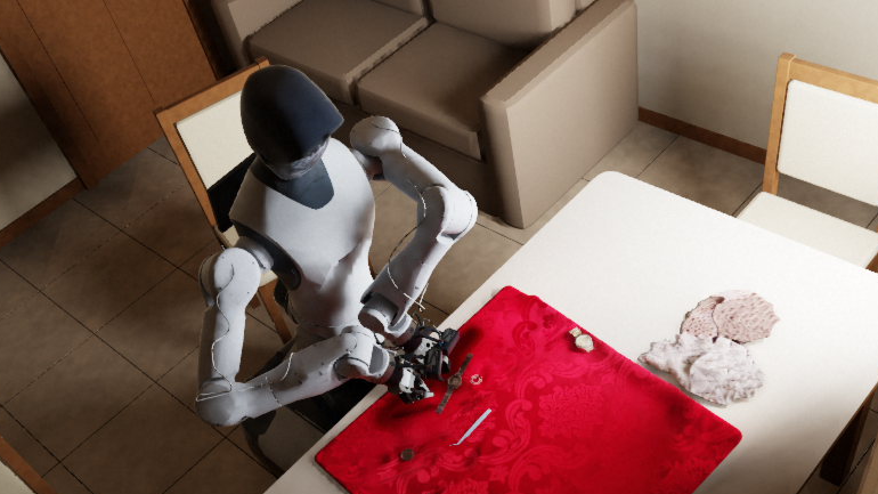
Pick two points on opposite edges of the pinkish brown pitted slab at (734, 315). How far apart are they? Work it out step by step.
Physical span ≈ 20.6 cm
Edge pixels: (693, 309), (775, 322)
Span in the image = √((775 - 693)² + (322 - 309)²) = 83 px
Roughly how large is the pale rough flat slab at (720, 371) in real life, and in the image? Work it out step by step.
Physical span ≈ 27.2 cm
Edge pixels: (659, 341), (757, 389)
Span in the image = √((757 - 659)² + (389 - 341)²) = 109 px
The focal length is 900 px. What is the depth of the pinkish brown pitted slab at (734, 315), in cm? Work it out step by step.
Depth = focal length · physical span / span in the image = 900 · 20.6 / 83 = 223.4 cm
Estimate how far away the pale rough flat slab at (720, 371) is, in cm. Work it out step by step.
Depth = focal length · physical span / span in the image = 900 · 27.2 / 109 = 224.6 cm
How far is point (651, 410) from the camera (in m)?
2.16
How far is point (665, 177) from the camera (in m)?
3.81
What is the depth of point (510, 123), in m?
3.32
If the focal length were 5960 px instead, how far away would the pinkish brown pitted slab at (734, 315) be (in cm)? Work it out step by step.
Depth = focal length · physical span / span in the image = 5960 · 20.6 / 83 = 1479.2 cm
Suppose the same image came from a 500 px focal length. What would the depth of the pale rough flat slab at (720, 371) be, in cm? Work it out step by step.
Depth = focal length · physical span / span in the image = 500 · 27.2 / 109 = 124.8 cm
